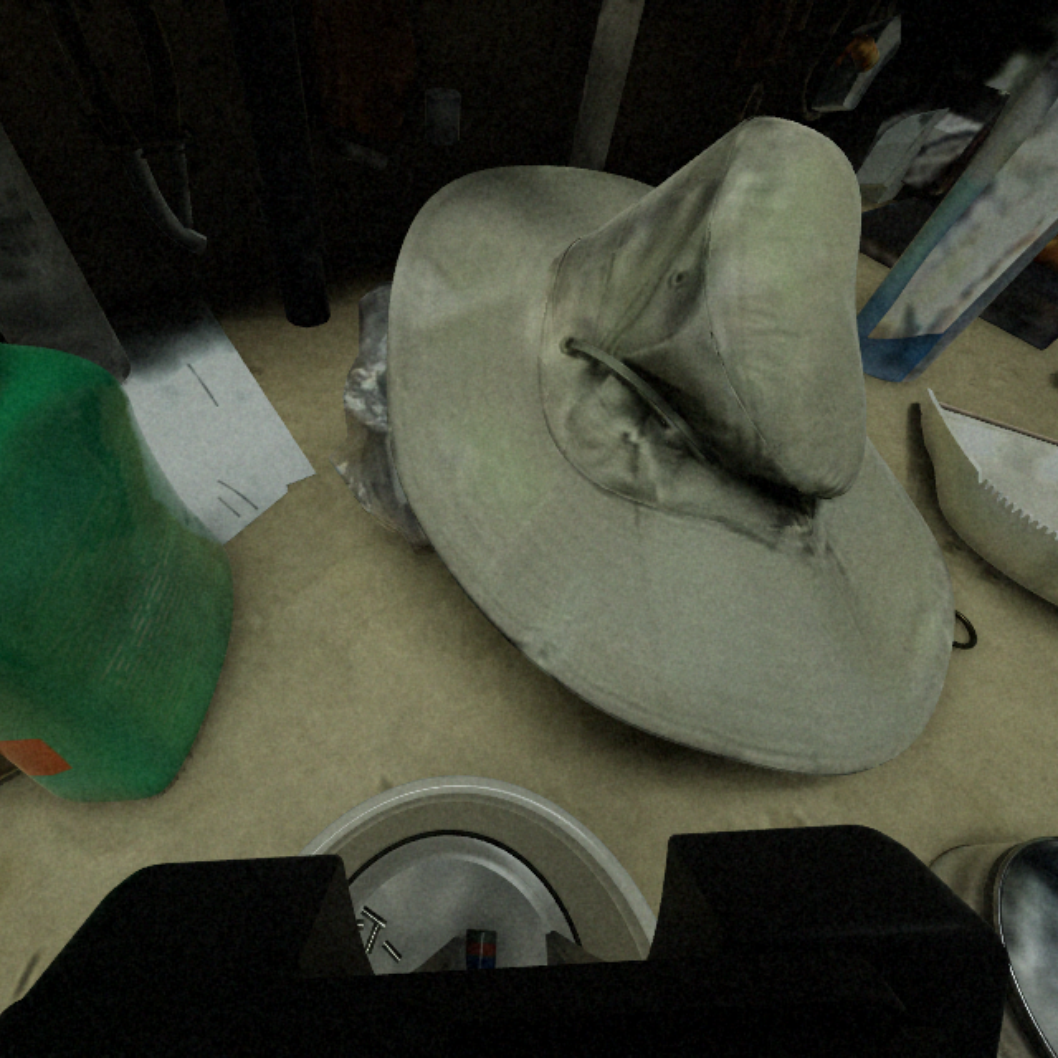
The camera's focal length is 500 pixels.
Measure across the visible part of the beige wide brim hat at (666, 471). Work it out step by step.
True size ~ 19.3 cm
Edges: (421, 529), (866, 425)
Apparent size = sqrt((866 - 421)**2 + (529 - 425)**2) = 457 px
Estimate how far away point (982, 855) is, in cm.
18.5
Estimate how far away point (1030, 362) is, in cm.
44.5
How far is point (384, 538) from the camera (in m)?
0.270
